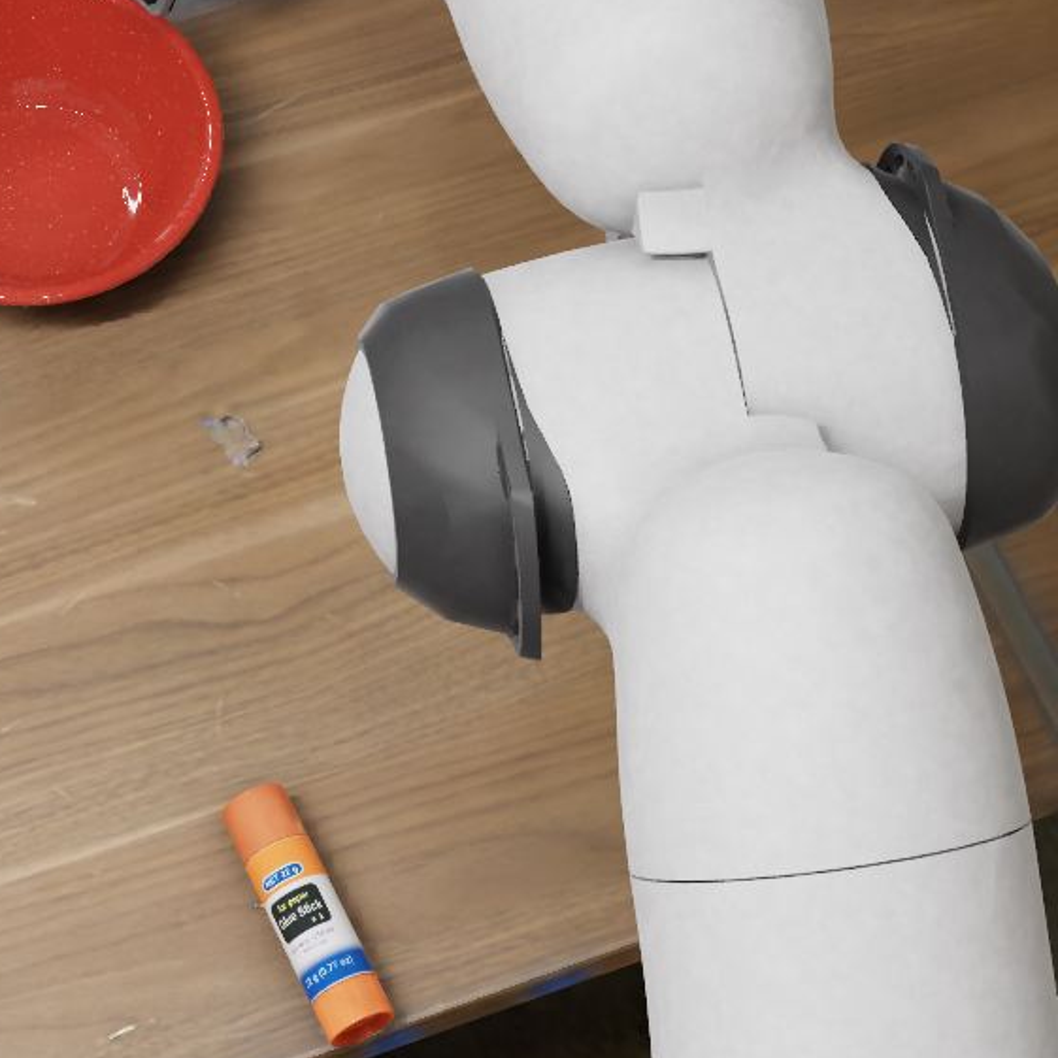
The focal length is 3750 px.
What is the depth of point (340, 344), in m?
1.60
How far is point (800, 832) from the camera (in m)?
0.97
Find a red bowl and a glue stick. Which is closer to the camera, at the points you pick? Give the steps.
Red bowl: pixel (29, 112), depth ≈ 164.7 cm
Glue stick: pixel (346, 1004), depth ≈ 143.2 cm
Compare the depths: 143.2 < 164.7
Answer: glue stick
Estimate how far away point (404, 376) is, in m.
1.07
